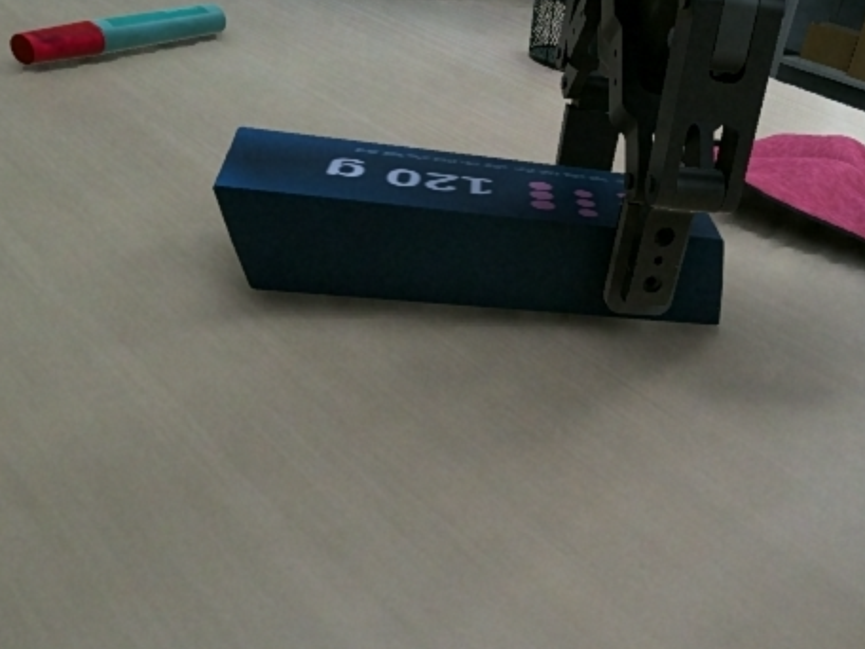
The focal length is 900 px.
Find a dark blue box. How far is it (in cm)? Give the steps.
Position in the image: (497, 243)
Edges: (218, 205), (724, 247)
Apparent size = √((724 − 218)² + (247 − 205)²) = 508 px
Actual size ≈ 15.7 cm
Depth = focal length × actual size ÷ apparent size = 900 × 15.7 ÷ 508 = 27.8 cm
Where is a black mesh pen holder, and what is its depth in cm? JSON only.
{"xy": [541, 57], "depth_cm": 63.0}
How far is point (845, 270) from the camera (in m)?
0.39
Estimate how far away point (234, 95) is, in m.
0.44
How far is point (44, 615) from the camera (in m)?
0.16
